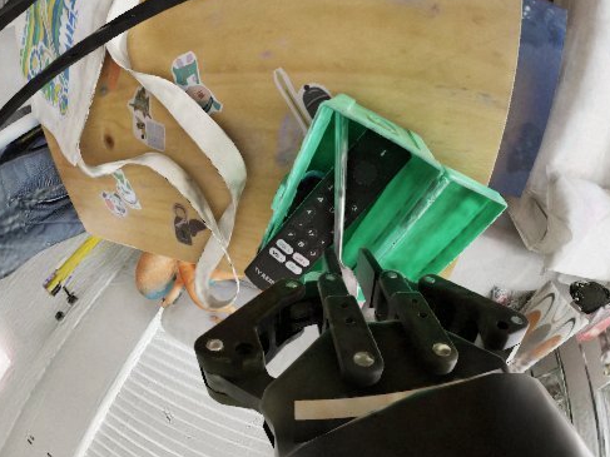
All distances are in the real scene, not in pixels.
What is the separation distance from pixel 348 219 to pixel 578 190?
93.6cm

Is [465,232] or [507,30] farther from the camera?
[465,232]

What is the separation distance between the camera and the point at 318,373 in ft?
0.237

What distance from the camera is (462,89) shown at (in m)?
0.150

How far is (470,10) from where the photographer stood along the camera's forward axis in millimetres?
114

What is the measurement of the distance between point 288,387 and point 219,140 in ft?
0.644

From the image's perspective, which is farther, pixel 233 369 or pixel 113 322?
pixel 113 322

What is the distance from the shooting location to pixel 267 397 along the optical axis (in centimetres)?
6.5

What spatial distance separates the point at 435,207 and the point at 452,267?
80 mm

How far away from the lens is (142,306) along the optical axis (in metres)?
1.308

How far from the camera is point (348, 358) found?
70 mm

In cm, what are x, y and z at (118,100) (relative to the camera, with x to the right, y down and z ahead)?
(-20.0, -13.7, 22.3)

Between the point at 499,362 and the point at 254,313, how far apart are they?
0.294 feet

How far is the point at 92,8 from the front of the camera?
145mm

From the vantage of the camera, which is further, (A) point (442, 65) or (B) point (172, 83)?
(B) point (172, 83)

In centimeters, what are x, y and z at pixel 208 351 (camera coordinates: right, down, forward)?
(-3.0, 3.9, 7.6)

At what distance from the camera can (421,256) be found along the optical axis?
23.4 cm
